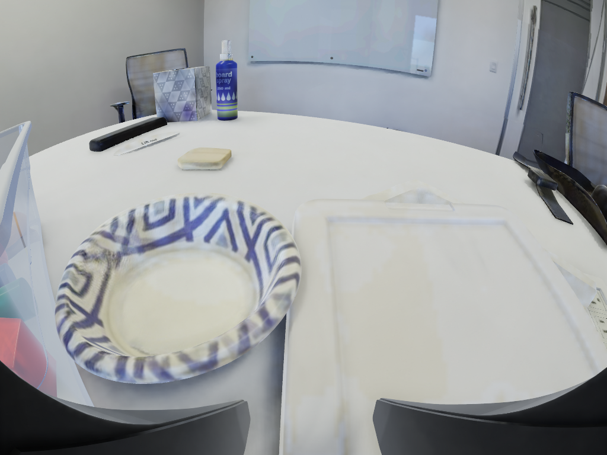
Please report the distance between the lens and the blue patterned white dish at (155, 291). 170 millimetres.
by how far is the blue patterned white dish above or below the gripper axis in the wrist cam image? 4 millimetres up.
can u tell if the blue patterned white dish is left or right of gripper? Left.
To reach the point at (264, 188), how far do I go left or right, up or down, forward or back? 47 millimetres left, 56 millimetres up, 243 millimetres forward.
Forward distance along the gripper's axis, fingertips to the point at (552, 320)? 37 millimetres.
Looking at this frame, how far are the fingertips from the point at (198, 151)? 379 millimetres.
